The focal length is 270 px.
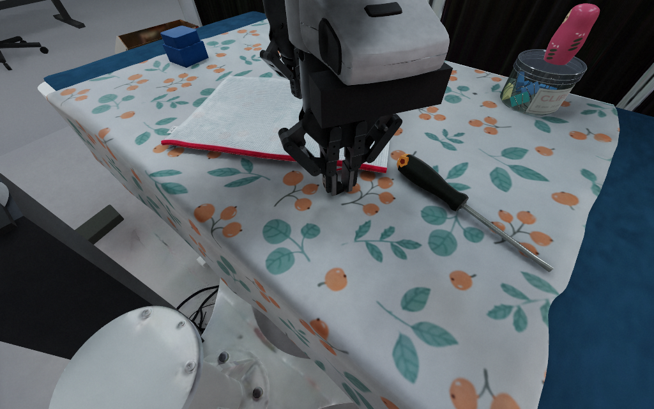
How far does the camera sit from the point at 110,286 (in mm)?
476

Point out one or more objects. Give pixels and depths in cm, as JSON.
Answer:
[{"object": "clear plastic jar", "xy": [540, 100], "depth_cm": 43.1}, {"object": "black screwdriver", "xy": [412, 172], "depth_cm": 33.8}, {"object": "pink nesting doll", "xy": [582, 17], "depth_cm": 37.1}, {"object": "blue block", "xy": [184, 45], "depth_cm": 57.5}]

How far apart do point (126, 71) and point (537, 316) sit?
82.7 centimetres

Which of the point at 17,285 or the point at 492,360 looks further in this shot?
the point at 17,285

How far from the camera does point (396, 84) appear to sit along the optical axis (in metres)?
0.17

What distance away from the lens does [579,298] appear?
0.845 ft

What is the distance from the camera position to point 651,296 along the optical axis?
25.7 cm

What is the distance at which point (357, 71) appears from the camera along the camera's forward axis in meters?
0.14

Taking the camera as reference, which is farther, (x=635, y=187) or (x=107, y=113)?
(x=107, y=113)

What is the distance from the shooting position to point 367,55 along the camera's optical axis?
0.460ft

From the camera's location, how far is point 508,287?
262 millimetres

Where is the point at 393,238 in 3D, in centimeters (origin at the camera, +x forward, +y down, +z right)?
(30.2, 3.8, 7.5)

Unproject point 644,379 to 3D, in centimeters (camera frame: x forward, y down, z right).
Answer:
(21.5, 14.1, 25.4)

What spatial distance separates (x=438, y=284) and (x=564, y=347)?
11.0 cm

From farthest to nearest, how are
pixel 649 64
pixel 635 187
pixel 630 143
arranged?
pixel 649 64, pixel 630 143, pixel 635 187

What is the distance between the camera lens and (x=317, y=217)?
0.32 meters

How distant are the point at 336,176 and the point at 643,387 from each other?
313mm

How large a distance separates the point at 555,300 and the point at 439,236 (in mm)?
117
